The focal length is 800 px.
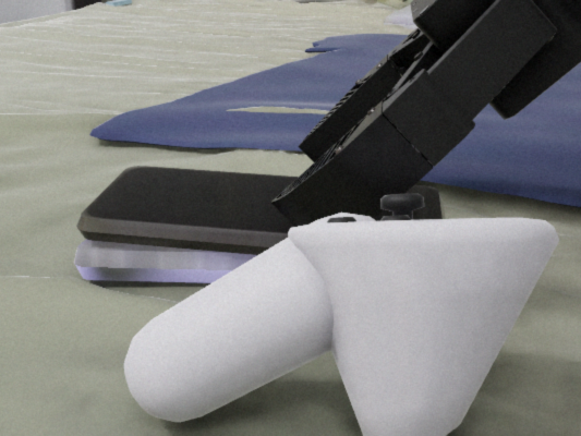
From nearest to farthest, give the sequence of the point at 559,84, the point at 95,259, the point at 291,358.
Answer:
the point at 291,358 < the point at 95,259 < the point at 559,84

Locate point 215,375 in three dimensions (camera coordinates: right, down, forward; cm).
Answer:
(-2.2, 4.5, 23.0)

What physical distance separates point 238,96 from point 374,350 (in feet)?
1.609

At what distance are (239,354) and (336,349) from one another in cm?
2.8

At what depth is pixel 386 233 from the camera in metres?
0.206

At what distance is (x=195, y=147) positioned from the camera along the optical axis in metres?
0.541

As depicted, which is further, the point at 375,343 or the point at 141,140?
the point at 141,140

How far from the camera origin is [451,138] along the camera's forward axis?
28.2cm

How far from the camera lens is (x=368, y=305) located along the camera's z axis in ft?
0.700

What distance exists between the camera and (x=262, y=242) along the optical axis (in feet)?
1.095

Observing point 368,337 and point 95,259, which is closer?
point 368,337

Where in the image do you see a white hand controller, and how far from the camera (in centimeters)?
(395, 364), 21.5 centimeters

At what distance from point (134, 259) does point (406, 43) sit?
16.3 centimetres

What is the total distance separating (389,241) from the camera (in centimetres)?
20.6

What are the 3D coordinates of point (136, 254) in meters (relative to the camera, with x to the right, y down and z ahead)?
(-0.067, 0.016, 0.346)

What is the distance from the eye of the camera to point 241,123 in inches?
23.16

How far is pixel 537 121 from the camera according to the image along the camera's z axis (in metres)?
0.596
